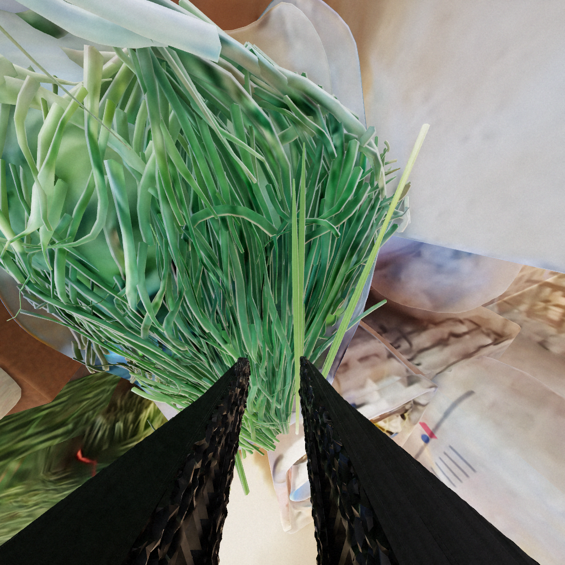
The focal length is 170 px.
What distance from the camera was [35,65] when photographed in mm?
84

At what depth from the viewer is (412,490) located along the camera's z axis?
2.9cm

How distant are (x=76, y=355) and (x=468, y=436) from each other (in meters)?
0.87

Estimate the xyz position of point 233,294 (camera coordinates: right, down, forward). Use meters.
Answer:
(-0.048, 0.012, 0.167)

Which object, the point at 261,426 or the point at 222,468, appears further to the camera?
the point at 261,426

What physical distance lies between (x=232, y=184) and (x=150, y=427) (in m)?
0.76

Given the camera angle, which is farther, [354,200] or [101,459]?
[101,459]

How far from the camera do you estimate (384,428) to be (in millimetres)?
484

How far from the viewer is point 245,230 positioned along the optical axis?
135 millimetres

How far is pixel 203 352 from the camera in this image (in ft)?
0.70

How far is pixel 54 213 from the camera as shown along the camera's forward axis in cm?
8.8

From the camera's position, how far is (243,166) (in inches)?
3.50

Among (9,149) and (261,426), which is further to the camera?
(261,426)

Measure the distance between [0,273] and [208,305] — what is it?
18.4 centimetres

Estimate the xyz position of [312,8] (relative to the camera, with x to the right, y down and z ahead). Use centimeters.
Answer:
(2.1, -19.2, 11.9)

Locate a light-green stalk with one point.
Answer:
[353, 300]

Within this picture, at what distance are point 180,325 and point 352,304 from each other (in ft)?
0.55

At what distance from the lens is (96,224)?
94 mm
